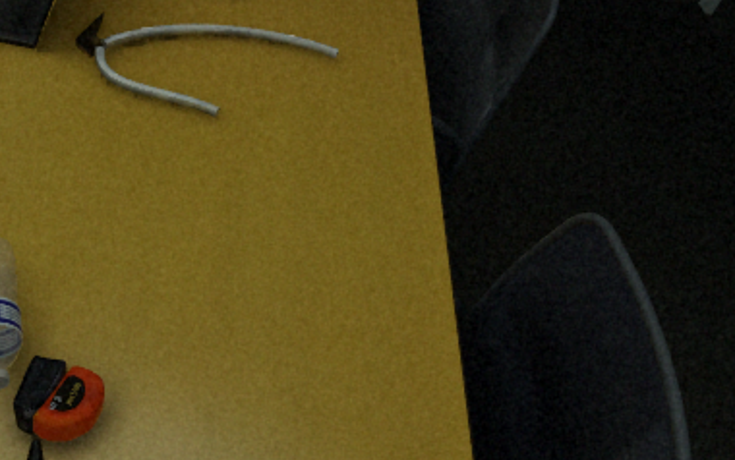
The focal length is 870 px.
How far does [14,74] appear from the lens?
124.8 centimetres

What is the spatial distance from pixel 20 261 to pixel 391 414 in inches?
19.02

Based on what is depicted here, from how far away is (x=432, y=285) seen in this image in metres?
1.177

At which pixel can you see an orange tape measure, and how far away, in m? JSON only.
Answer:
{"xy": [58, 410], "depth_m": 0.854}

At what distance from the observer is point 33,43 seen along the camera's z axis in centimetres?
128.9

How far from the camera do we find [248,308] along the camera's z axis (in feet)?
3.497

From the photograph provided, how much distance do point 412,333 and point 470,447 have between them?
0.164 meters

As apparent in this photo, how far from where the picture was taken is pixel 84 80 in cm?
127.9

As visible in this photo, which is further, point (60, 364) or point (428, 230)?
point (428, 230)

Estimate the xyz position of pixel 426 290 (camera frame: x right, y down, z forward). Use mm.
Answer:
(75, 81, 1166)

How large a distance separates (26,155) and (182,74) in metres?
0.304

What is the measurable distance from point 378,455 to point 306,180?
43.8 centimetres

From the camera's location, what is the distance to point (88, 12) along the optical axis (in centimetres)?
139.6

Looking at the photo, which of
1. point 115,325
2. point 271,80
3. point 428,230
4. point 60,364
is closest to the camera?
point 60,364

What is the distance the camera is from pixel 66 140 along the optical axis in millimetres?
1183

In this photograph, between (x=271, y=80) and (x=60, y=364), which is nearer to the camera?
(x=60, y=364)

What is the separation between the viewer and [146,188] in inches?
45.65

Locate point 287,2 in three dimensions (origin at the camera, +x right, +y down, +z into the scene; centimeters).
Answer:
(-14.4, -40.0, 155.7)
